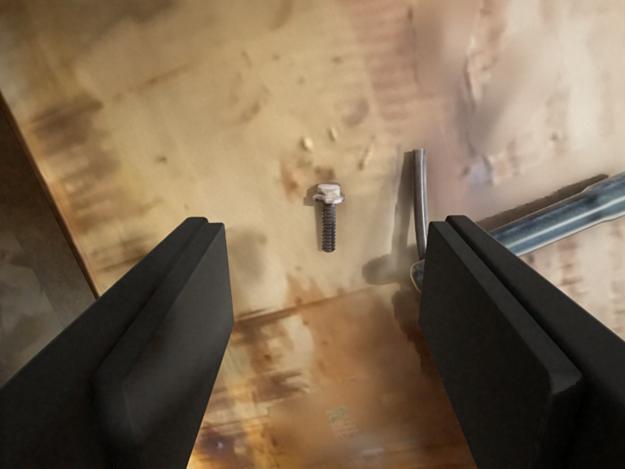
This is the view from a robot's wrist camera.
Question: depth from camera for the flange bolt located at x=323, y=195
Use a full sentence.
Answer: The flange bolt located at x=323, y=195 appears at a camera distance of 15.0 cm.

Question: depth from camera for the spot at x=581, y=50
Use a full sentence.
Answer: The spot at x=581, y=50 appears at a camera distance of 13.3 cm.

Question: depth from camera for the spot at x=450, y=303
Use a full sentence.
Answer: The spot at x=450, y=303 appears at a camera distance of 6.0 cm.

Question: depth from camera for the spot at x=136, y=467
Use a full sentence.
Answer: The spot at x=136, y=467 appears at a camera distance of 3.8 cm.

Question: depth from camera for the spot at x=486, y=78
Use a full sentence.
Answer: The spot at x=486, y=78 appears at a camera distance of 14.0 cm.

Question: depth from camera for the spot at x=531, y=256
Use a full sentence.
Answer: The spot at x=531, y=256 appears at a camera distance of 15.4 cm.

